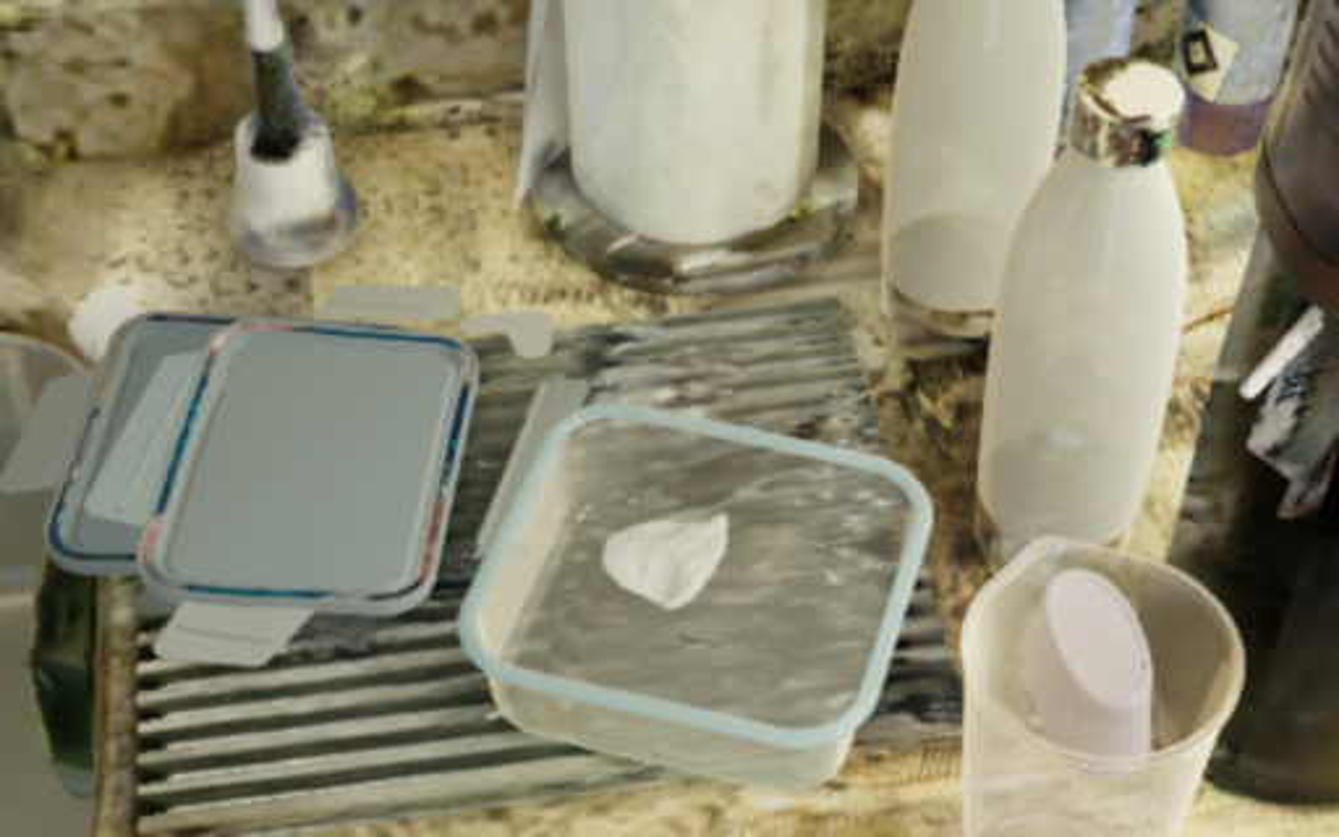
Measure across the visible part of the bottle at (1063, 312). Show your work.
Physical size: about 8.0 cm
Edge pixels: (996, 303), (1181, 329)
Size in the image = sqrt((1181 - 996)^2 + (329 - 303)^2) = 187 px
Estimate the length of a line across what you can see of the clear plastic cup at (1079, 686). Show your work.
Physical size: about 10.1 cm
Edge pixels: (965, 686), (1242, 686)
Size in the image = 1242 - 965 = 277 px
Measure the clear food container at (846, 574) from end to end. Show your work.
Physical size: about 18.7 cm
Edge pixels: (492, 542), (896, 643)
Size in the image = sqrt((896 - 492)^2 + (643 - 542)^2) = 416 px
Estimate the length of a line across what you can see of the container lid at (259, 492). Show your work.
Physical size: about 17.3 cm
Edge pixels: (97, 479), (449, 508)
Size in the image = sqrt((449 - 97)^2 + (508 - 479)^2) = 353 px
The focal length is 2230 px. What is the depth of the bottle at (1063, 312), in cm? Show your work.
Distance from the camera = focal length * physical size / size in the image = 2230 * 8.0 / 187 = 95.4 cm
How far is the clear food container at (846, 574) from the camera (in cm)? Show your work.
Distance from the camera = focal length * physical size / size in the image = 2230 * 18.7 / 416 = 100.2 cm
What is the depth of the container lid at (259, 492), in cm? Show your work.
Distance from the camera = focal length * physical size / size in the image = 2230 * 17.3 / 353 = 109.3 cm
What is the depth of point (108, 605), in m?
1.076
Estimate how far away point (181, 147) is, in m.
1.303
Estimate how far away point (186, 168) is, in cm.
129.8
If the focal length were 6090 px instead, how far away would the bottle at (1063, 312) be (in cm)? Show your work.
Distance from the camera = focal length * physical size / size in the image = 6090 * 8.0 / 187 = 260.5 cm
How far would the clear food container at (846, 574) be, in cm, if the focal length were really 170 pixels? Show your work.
Distance from the camera = focal length * physical size / size in the image = 170 * 18.7 / 416 = 7.6 cm
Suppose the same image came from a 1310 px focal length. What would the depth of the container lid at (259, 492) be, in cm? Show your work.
Distance from the camera = focal length * physical size / size in the image = 1310 * 17.3 / 353 = 64.2 cm
